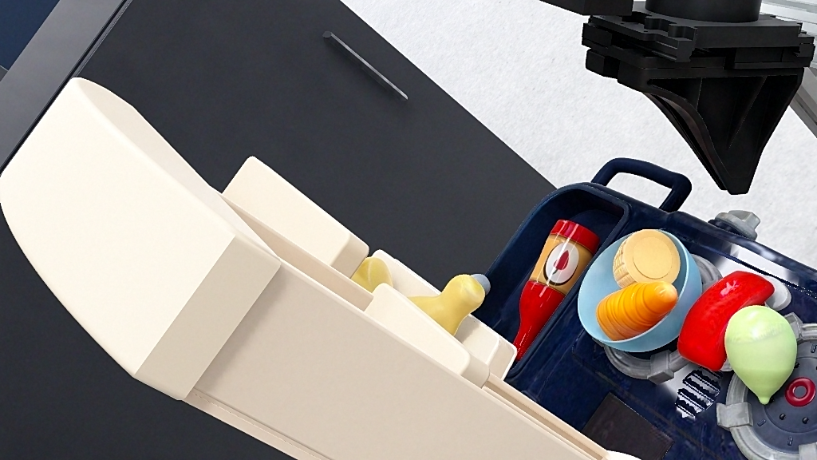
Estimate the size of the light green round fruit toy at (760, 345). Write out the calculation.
Physical span ~ 3.9 cm
Opposite edges: (733, 314), (788, 378)
Apparent span = sqrt((788 - 733)**2 + (378 - 314)**2) = 84 px
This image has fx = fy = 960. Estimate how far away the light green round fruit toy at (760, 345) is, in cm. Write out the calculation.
Distance from the camera = focal length * physical span / apparent span = 960 * 3.9 / 84 = 44.6 cm
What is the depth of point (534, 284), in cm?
64.0
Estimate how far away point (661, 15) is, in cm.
47.8
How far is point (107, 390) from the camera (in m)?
1.253
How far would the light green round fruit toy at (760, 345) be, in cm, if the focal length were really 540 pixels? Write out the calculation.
Distance from the camera = focal length * physical span / apparent span = 540 * 3.9 / 84 = 25.1 cm
